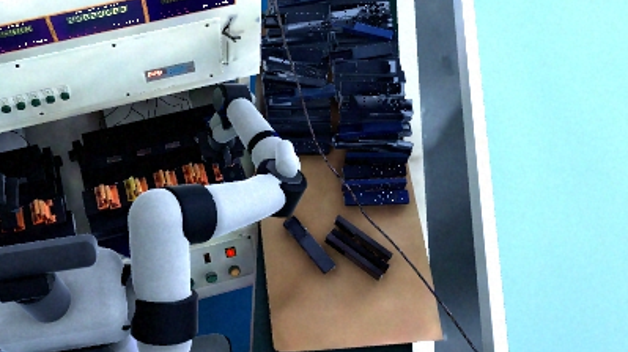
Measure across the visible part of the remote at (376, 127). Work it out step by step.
Real size ≈ 15.1 cm
Opposite edges: (338, 131), (402, 125)
Size in the image = sqrt((402 - 338)^2 + (131 - 125)^2) = 64 px
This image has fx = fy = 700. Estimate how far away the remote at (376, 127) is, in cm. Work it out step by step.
Depth = focal length * real size / size in the image = 700 * 15.1 / 64 = 165.2 cm
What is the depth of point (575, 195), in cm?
118.1
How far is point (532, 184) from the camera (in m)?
1.188
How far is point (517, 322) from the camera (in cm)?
108.7
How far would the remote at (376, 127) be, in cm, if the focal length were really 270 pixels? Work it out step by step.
Depth = focal length * real size / size in the image = 270 * 15.1 / 64 = 63.7 cm
